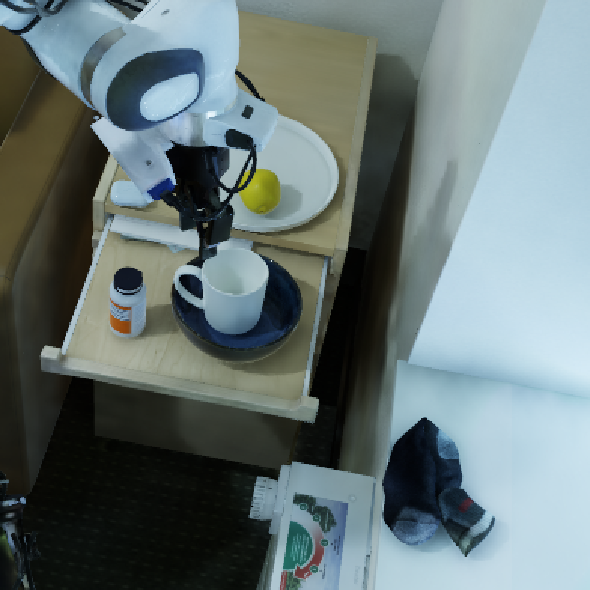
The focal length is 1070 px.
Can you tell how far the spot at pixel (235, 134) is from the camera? About 1.15 metres.
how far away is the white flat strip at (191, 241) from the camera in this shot About 1.63 metres.
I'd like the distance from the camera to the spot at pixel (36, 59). About 1.11 metres.
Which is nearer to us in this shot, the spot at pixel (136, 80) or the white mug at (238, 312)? The spot at pixel (136, 80).
